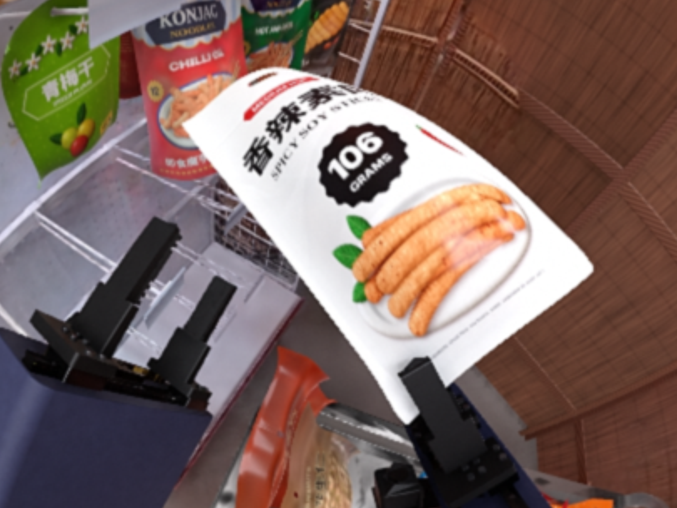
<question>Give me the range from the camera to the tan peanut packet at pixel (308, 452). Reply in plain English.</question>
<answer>40.0 centimeters.</answer>
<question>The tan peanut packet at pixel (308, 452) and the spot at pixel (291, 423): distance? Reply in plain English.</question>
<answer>I'd say 4.3 centimeters.</answer>
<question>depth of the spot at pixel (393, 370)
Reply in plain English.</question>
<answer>Close to 18.1 centimeters.</answer>
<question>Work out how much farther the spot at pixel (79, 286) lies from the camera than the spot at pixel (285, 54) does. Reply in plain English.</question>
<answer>The spot at pixel (79, 286) sits 20.1 centimeters further back.</answer>
